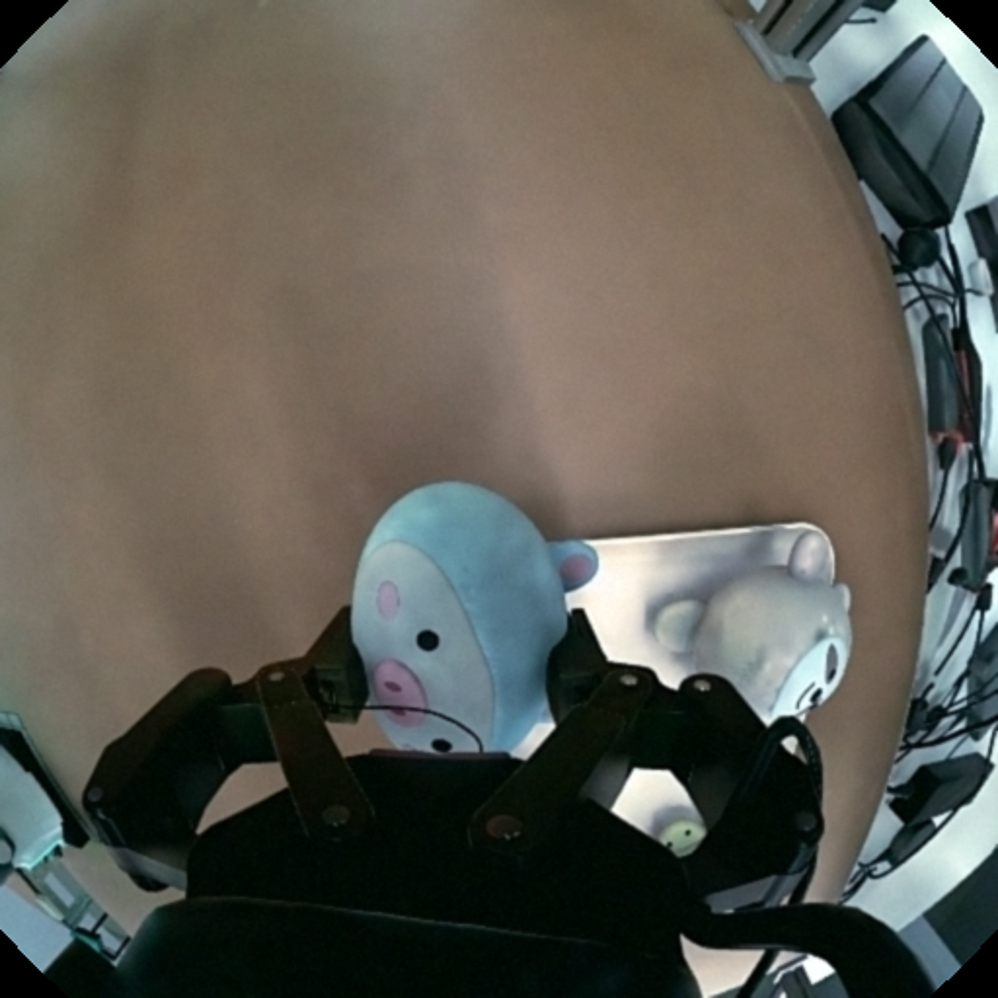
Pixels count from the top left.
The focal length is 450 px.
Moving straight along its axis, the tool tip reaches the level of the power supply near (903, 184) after 5.0 cm.
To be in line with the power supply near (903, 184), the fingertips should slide 31.8 cm to the right.
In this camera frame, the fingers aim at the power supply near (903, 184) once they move up.
